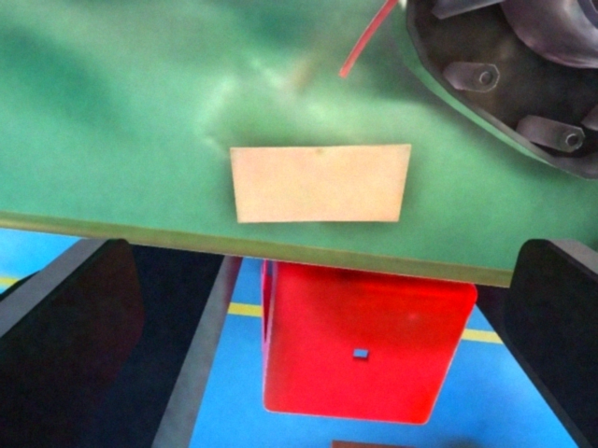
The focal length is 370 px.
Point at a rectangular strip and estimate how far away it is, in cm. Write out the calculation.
Position in the image: (291, 175)
Edges: (233, 184), (405, 182)
Size in pixels = √((405 − 233)² + (184 − 182)²) = 172 px
Real size ≈ 5.1 cm
Distance = focal length × real size ÷ size in pixels = 370 × 5.1 ÷ 172 = 11.0 cm
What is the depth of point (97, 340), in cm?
5.8
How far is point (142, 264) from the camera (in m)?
0.45
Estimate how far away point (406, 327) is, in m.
0.50
